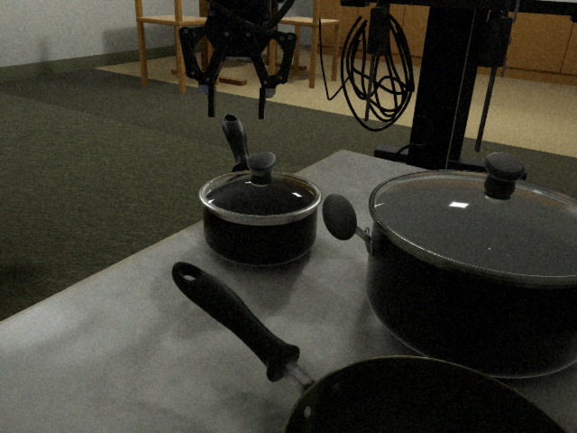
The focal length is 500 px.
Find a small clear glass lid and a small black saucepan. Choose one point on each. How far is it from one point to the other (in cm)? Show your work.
Small clear glass lid: pixel (255, 195), depth ≈ 57.9 cm
Small black saucepan: pixel (254, 252), depth ≈ 57.5 cm
Offset across the image ≈ 6.6 cm
Depth offset = 57.9 - 57.5 = 0.4 cm
Distance = √(offset across the image² + depth offset²) = √(6.6² + 0.4²) = 6.6 cm
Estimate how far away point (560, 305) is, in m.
0.396
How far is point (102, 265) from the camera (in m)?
1.420
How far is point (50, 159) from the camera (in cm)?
217.6
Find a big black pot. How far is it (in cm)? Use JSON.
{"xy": [496, 317], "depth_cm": 40.2}
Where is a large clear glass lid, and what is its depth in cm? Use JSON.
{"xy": [454, 222], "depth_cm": 43.4}
